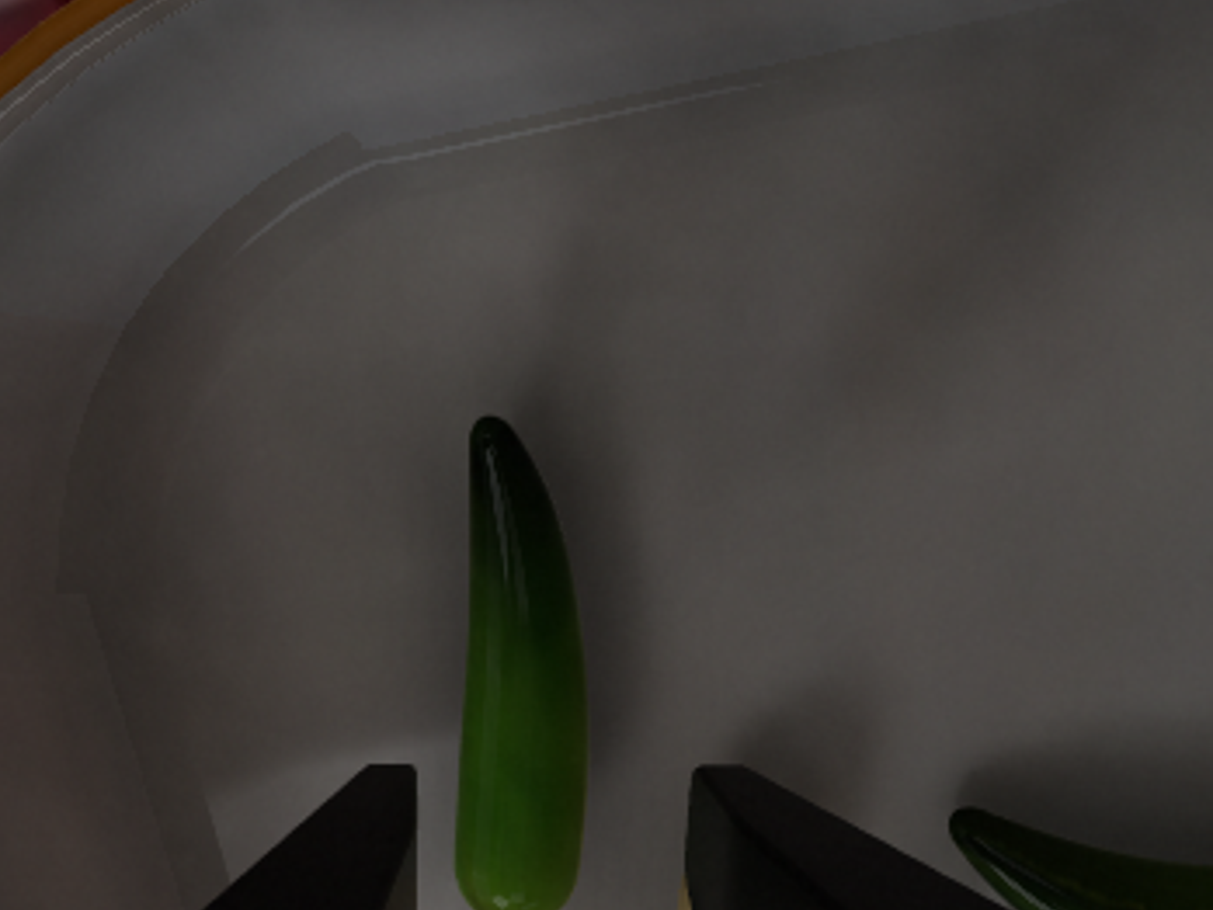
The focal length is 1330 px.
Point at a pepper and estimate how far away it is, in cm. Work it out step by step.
Location: (509, 547)
Edges: (466, 670), (586, 675)
Size in the image = √((586 - 466)² + (675 - 670)²) = 120 px
Actual size ≈ 1.1 cm
Distance = focal length · actual size / size in the image = 1330 · 1.1 / 120 = 12.2 cm
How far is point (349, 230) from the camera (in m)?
0.118
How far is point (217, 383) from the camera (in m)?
0.122
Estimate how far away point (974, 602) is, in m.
0.133
